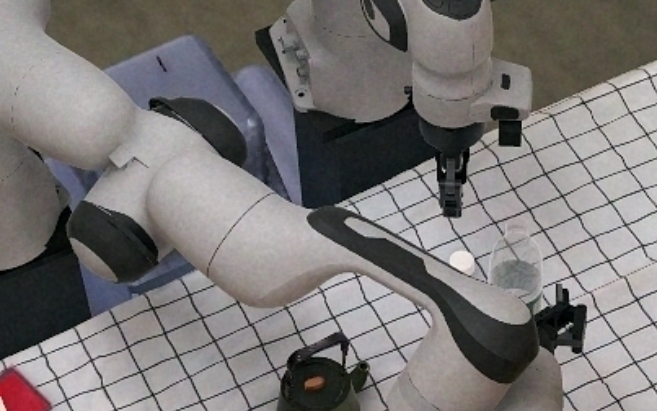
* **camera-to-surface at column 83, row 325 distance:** 2.57 m
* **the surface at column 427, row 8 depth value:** 2.24 m
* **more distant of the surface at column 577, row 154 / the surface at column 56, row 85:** The surface at column 577, row 154
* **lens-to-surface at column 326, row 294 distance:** 2.57 m
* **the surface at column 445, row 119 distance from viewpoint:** 2.35 m
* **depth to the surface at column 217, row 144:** 2.24 m
